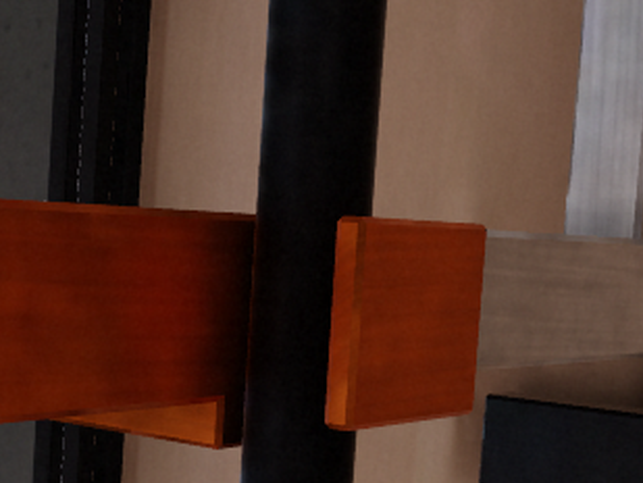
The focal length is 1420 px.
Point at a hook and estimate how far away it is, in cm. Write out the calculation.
Pixel: (173, 282)
Edges: (50, 420), (62, 202)
Size in the image = √((62 - 50)² + (420 - 202)²) = 218 px
Real size ≈ 2.0 cm
Depth = focal length × real size / size in the image = 1420 × 2.0 / 218 = 13.0 cm
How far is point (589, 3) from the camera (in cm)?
24.4
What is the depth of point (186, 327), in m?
0.144
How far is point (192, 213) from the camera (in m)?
0.143
